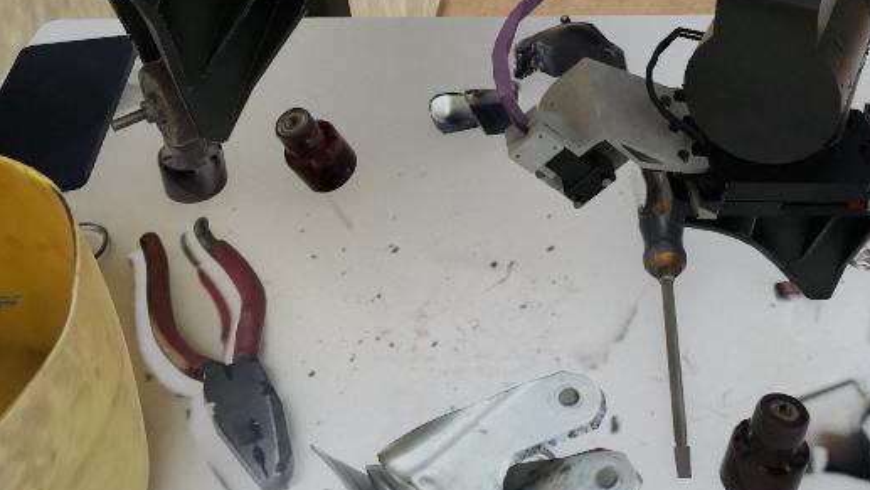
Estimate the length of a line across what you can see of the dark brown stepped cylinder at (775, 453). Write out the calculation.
True size ≈ 3.3 cm
Edges: (730, 436), (807, 466)
Apparent size = √((807 − 730)² + (466 − 436)²) = 83 px
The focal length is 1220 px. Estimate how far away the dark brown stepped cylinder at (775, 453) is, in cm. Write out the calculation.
Depth = focal length × true size / apparent size = 1220 × 3.3 / 83 = 48.5 cm
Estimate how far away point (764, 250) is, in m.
0.570
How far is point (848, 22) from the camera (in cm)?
44.0
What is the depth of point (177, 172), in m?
0.691
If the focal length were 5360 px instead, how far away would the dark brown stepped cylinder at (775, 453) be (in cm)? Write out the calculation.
Depth = focal length × true size / apparent size = 5360 × 3.3 / 83 = 213.1 cm
